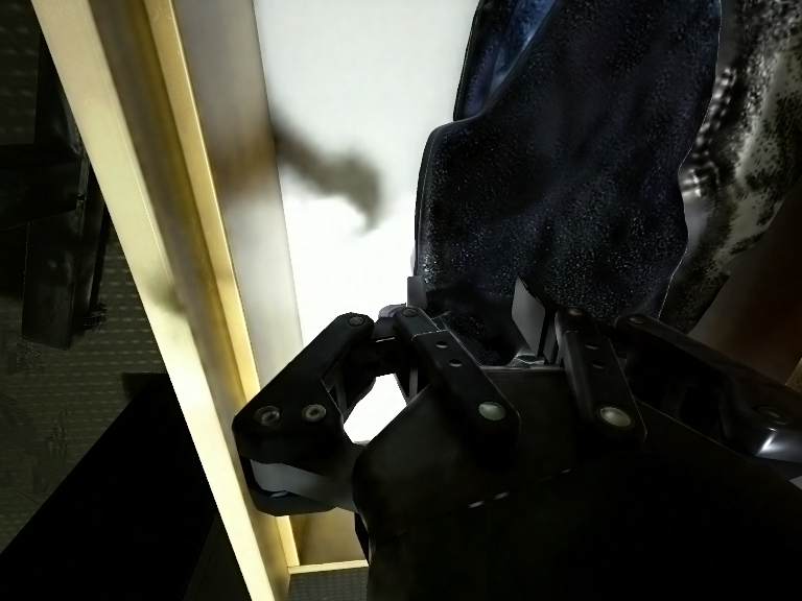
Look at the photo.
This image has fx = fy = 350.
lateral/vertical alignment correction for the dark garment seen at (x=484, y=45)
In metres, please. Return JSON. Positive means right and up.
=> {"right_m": 0.025, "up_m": 0.126}
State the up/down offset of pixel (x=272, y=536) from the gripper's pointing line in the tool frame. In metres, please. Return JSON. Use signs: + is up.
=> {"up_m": -0.237}
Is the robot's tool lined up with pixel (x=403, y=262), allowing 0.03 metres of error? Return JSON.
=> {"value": false}
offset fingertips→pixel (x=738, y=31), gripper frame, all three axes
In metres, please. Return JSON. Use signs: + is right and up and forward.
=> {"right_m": 0.185, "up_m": 0.129, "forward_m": 0.125}
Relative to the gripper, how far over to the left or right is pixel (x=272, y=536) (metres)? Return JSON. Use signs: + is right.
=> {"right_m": -0.141}
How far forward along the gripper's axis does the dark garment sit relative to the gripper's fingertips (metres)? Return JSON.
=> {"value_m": 0.147}
